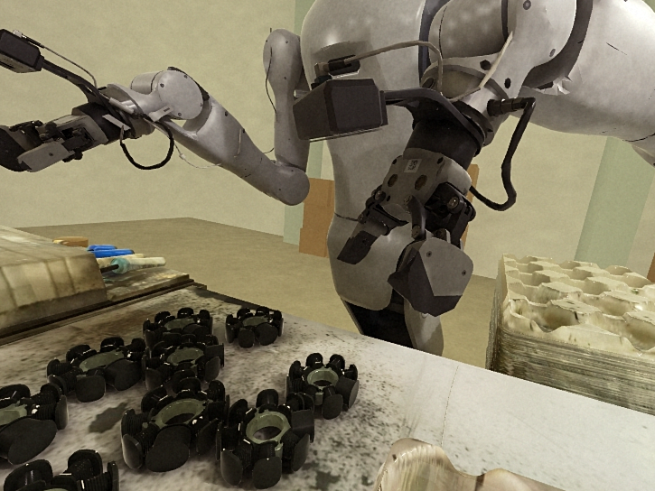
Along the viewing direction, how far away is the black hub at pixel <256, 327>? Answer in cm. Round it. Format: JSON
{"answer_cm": 45}
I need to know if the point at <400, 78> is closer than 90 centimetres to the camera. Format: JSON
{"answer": true}
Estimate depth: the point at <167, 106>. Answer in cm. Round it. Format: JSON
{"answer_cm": 51}
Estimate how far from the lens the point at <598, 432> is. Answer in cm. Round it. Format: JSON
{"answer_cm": 28}
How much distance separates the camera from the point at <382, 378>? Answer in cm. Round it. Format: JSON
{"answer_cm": 37}
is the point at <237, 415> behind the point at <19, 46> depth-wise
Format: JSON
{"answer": false}
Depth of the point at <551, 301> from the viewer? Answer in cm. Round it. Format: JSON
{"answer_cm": 47}
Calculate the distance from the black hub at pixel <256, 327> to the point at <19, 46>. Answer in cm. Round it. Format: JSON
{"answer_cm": 44}
